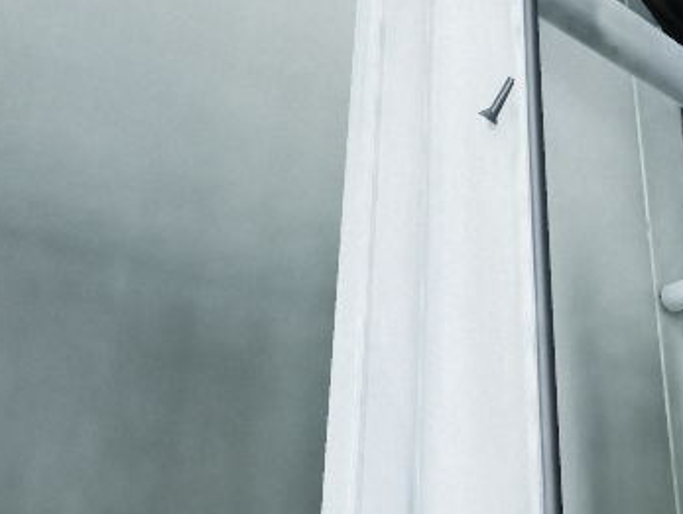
Please tell me the depth of the spot at 262,176 as seen from the camera.
[A] 573 mm [B] 131 mm [C] 274 mm
[A] 573 mm
Distance of the spot at 654,479 relative to the spot at 363,406?
[A] 619 mm [B] 305 mm
[A] 619 mm
Check which of the spot at 493,188 and the spot at 650,249 is farther from the camera.
[A] the spot at 650,249 [B] the spot at 493,188
[A] the spot at 650,249
What's the camera's distance to the spot at 654,479?
[A] 630 mm [B] 1250 mm [C] 2480 mm
[A] 630 mm
99 mm — is the spot at 363,406 closer than that to the camera?
[A] Yes [B] No
[B] No
Tell me the distance from the camera to the spot at 355,294.
[A] 578 mm [B] 353 mm [C] 216 mm [D] 132 mm
[C] 216 mm
How far does the camera sit from the spot at 406,327?
[A] 132 mm [B] 352 mm [C] 215 mm
[C] 215 mm
